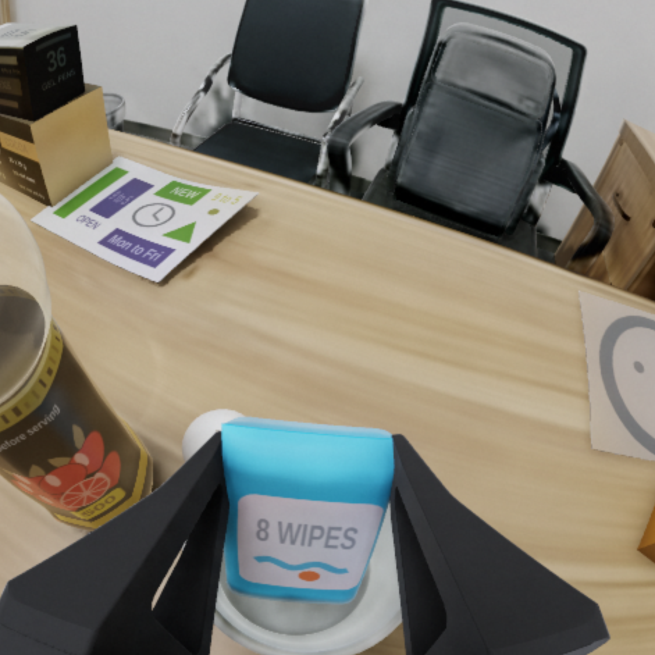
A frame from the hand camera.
[INFO] measured depth of the visitor chair at 312,18: 1030 mm
[INFO] the black box at 36,74 camera distance: 263 mm
[INFO] nearest to cam (the backpack at 480,86|the surface at 70,547): the surface at 70,547
[INFO] depth of the surface at 555,174: 921 mm
